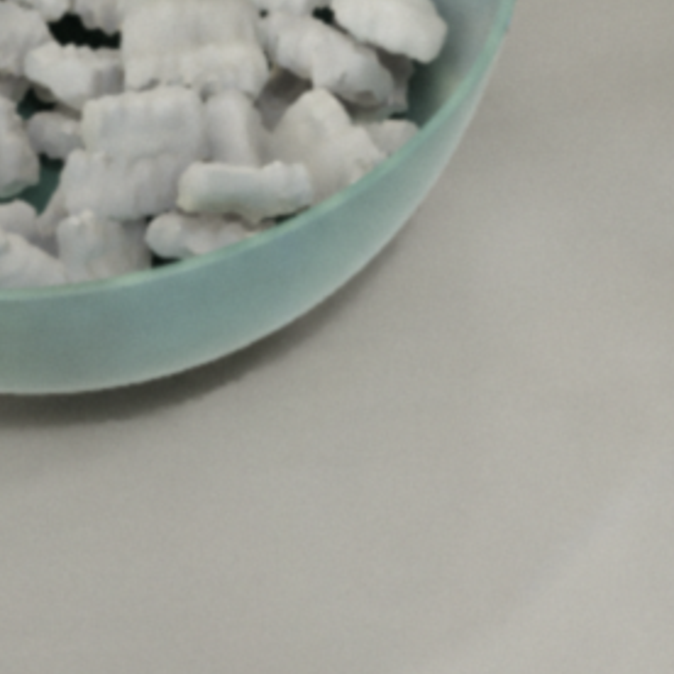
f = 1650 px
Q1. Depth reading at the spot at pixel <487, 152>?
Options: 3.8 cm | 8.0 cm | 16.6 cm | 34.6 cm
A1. 34.6 cm

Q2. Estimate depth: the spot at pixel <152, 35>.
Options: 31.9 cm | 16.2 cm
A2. 31.9 cm

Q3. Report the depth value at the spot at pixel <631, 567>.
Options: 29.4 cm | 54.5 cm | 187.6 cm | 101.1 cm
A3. 29.4 cm

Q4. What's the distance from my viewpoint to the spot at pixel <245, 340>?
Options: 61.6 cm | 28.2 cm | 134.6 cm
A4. 28.2 cm

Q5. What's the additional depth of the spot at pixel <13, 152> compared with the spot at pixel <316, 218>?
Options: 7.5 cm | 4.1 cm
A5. 7.5 cm

